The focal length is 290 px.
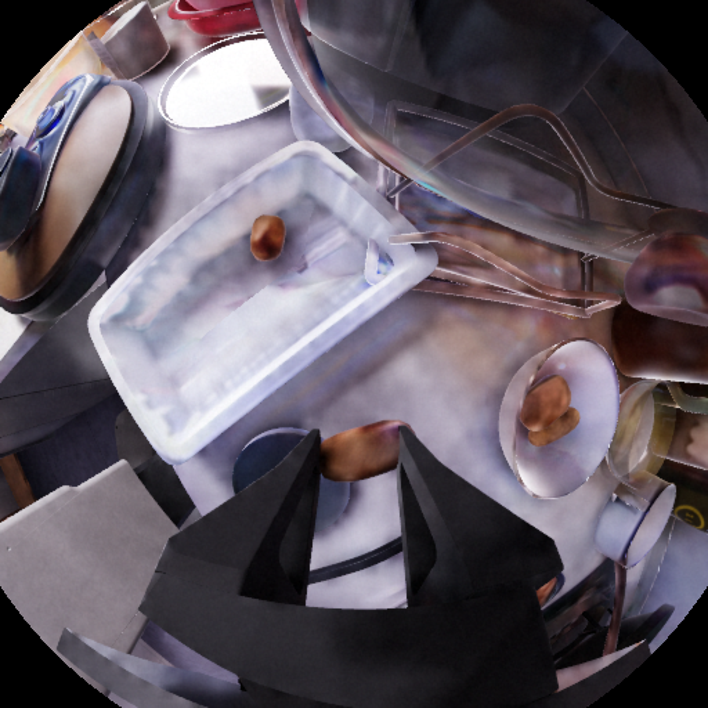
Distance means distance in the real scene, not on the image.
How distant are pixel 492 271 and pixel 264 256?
17.9cm

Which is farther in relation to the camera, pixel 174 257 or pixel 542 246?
pixel 542 246

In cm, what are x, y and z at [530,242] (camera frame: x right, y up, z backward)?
(16.2, 10.2, -22.0)

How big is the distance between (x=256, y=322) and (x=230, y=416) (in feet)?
0.24

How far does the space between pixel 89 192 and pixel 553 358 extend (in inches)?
16.44

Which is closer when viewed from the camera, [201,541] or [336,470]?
[201,541]

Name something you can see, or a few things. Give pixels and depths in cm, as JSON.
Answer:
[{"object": "white tray", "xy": [217, 327], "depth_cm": 20.0}, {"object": "black ladle", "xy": [328, 571], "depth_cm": 20.7}, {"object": "glass jar", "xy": [660, 393], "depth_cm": 21.2}]

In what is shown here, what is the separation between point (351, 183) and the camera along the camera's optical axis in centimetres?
16.3

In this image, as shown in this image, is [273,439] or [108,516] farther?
[108,516]

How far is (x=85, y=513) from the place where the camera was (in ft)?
0.65

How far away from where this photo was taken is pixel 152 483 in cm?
36.2

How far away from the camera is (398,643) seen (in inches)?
1.11

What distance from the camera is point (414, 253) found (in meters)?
0.17

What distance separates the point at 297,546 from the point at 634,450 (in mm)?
391

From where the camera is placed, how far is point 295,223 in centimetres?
20.2

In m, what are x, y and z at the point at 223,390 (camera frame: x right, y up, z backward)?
(-0.098, -0.027, -0.202)

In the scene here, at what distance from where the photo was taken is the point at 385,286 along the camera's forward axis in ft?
0.55

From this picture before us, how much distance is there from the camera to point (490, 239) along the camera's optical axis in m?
0.22
